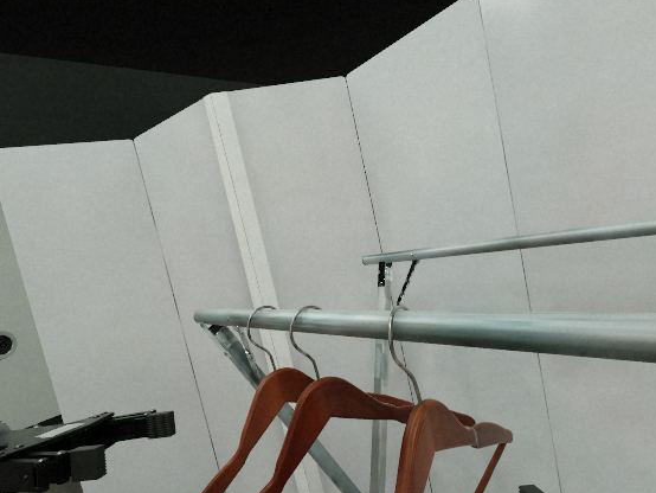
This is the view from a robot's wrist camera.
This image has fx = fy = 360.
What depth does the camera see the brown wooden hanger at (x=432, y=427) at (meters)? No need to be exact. Around 0.31 meters.
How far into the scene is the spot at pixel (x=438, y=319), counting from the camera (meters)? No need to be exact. Approximately 0.27 meters.
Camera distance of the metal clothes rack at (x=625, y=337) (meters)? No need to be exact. The metal clothes rack at (x=625, y=337) sits about 0.18 meters away.
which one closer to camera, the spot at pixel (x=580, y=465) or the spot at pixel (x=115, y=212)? The nearer one is the spot at pixel (x=580, y=465).
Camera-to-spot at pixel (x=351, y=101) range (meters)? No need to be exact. The depth is 1.19 meters.
